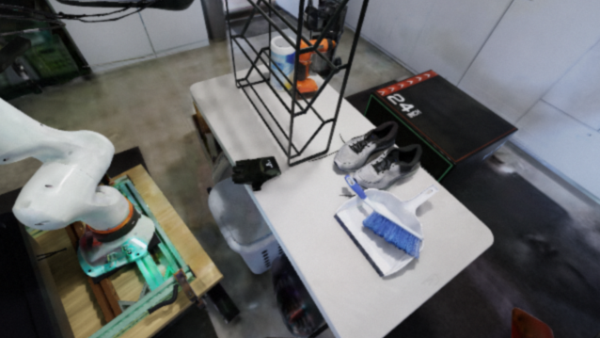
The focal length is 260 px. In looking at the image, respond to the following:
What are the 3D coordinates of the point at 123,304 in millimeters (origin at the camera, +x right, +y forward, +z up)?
(-513, 744, -394)

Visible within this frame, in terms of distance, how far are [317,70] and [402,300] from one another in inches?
41.20

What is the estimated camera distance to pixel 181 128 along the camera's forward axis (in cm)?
220.3

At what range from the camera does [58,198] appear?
1.726 ft

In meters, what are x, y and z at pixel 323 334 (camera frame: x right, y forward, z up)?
(0.123, 1.399, -0.884)

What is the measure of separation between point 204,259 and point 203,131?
0.819 metres

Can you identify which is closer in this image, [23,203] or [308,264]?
[23,203]

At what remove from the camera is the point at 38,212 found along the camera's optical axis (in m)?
0.501

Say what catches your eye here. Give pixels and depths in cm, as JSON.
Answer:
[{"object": "black rack", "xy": [311, 46], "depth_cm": 62.4}, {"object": "grey shoe", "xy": [390, 160], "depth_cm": 92.3}]

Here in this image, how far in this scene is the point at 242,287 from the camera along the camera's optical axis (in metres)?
1.501

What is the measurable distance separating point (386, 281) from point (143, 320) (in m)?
0.716

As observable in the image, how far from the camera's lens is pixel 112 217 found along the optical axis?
68.8 centimetres

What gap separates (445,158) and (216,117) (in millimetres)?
1315

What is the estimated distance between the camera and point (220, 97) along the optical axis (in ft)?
3.853

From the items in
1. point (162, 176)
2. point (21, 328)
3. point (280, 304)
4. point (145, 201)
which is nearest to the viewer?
point (21, 328)

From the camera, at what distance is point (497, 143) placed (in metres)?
1.733

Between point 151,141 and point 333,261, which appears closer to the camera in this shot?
point 333,261

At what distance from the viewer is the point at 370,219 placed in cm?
81.4
